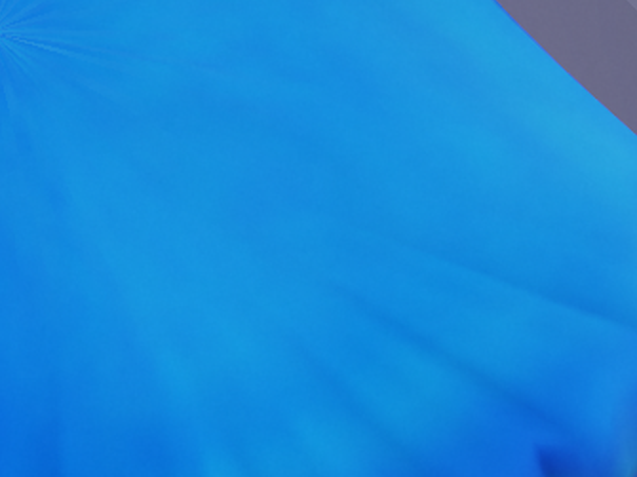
(1) Find the depth of the spot at [502, 44].
[a] 346 mm
[b] 609 mm
Solution: b
(2) Estimate the camera's range to the spot at [90, 255].
[a] 2469 mm
[b] 1205 mm
[c] 589 mm
Solution: c
(3) Tell me if the spot at [44, 95] is beyond 1000 mm from the camera.
[a] Yes
[b] No
Solution: b
(4) what is distance of the spot at [567, 259] to the camera
[a] 592 mm
[b] 394 mm
[c] 890 mm
[d] 262 mm
Solution: a
(5) Is the spot at [582, 337] nearer than 300 mm to the camera or not?
[a] No
[b] Yes
Solution: a
(6) Tell me how far into the scene the spot at [297, 154] sits, measured from the camera.
[a] 324 mm
[b] 597 mm
Solution: b
(7) From the viewpoint of this shot, is the spot at [586, 118] under 1000 mm away?
[a] Yes
[b] No
Solution: a
(8) How far are the spot at [582, 337] and the spot at [502, 44] from each other?
[a] 60 mm
[b] 91 mm
[c] 138 mm
[d] 39 mm
Solution: d
